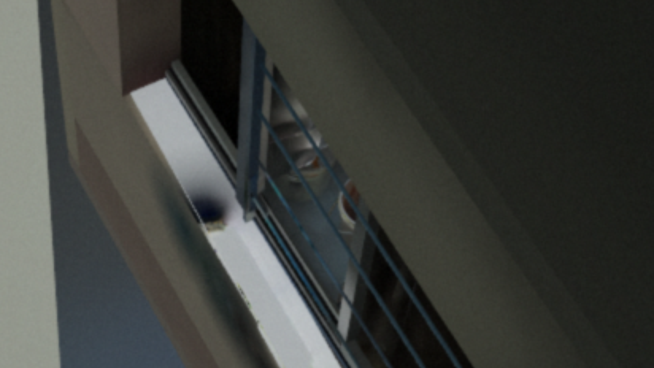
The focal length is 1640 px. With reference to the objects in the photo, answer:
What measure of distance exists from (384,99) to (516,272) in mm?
419

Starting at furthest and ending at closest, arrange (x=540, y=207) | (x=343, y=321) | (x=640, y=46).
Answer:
(x=343, y=321), (x=640, y=46), (x=540, y=207)

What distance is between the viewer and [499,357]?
2.933 metres

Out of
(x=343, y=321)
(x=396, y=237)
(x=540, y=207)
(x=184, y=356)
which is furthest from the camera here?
(x=184, y=356)

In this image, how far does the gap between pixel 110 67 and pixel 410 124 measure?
2.018 metres

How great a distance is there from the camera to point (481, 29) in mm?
2811

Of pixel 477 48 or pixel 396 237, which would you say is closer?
pixel 477 48

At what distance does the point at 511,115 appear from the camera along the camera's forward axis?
8.941 ft

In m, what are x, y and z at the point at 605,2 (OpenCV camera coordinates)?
(0.484, -0.316, 2.861)

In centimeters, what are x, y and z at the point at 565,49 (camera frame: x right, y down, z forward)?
(40.7, -22.9, 280.2)

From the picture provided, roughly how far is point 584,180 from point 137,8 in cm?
203.0

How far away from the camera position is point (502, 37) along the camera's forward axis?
110.47 inches

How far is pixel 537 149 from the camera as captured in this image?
2694mm

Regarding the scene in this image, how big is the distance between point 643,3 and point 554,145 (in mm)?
348

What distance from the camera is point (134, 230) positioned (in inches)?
210.72

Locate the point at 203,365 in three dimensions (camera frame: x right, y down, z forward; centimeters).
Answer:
(-39.3, 58.1, 523.2)

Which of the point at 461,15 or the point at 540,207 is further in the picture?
the point at 461,15

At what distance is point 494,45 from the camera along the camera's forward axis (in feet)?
9.173

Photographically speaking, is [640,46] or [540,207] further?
[640,46]

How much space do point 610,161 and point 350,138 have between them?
0.633 m

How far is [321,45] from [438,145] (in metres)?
0.418

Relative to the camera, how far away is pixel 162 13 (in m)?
4.495

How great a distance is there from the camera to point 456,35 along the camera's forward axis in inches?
110.25
